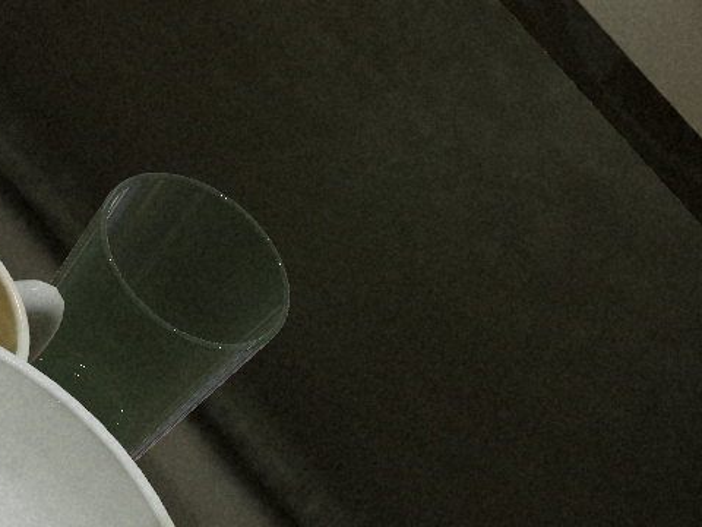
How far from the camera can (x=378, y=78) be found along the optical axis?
22.99 inches

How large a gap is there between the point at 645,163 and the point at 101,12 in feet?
0.70

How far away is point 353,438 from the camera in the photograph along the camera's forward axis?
25.21 inches

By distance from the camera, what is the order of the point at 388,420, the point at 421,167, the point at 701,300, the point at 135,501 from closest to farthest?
the point at 135,501 → the point at 701,300 → the point at 421,167 → the point at 388,420

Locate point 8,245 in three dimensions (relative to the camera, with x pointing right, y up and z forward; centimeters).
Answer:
(-12.6, 0.7, 65.0)

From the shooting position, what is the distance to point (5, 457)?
0.43 m

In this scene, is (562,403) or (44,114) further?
(44,114)

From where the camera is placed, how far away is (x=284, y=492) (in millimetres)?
654

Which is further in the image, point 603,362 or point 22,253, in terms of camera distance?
point 22,253

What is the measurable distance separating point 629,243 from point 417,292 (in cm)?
8.3

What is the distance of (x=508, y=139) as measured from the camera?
56.5cm

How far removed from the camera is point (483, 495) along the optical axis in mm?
618

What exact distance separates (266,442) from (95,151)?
126mm

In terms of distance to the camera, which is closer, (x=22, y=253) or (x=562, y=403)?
(x=562, y=403)

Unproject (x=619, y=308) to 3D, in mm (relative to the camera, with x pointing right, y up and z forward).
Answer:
(86, -14, 564)

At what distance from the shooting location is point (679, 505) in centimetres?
57.7

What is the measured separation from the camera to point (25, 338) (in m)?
0.50

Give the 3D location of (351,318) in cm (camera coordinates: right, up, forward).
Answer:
(0.0, -1.9, 62.3)

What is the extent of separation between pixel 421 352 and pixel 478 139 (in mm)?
83

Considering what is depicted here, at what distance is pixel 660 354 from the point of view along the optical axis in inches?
22.12

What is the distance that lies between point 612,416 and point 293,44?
164 millimetres

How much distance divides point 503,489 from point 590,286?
0.09 meters

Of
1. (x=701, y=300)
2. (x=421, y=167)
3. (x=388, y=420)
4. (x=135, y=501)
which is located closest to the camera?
(x=135, y=501)
